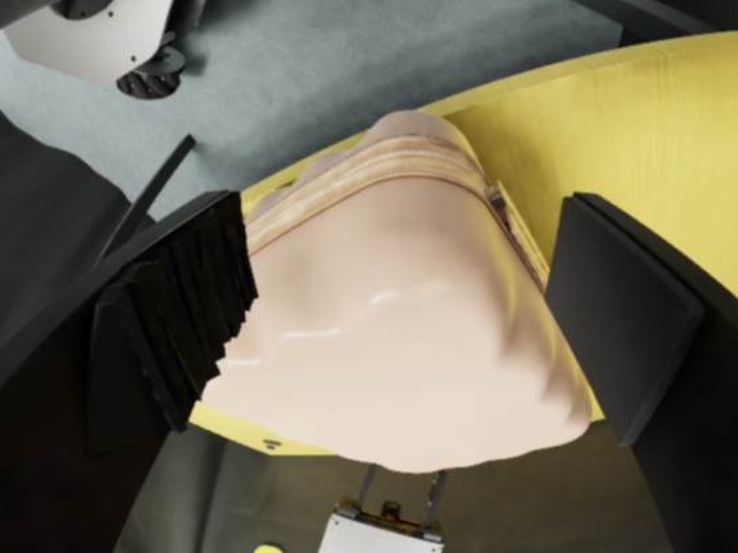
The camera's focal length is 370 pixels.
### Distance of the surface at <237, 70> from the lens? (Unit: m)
Looks like 0.863 meters.

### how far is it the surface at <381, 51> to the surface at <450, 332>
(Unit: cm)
About 89.6 centimeters.

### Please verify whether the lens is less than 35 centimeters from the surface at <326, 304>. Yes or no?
Yes.

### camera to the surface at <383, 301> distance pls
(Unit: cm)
The surface at <383, 301> sits about 12.7 centimeters away.

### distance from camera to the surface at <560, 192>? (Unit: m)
Approximately 0.245 meters.

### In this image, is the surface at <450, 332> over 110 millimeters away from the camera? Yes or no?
Yes.

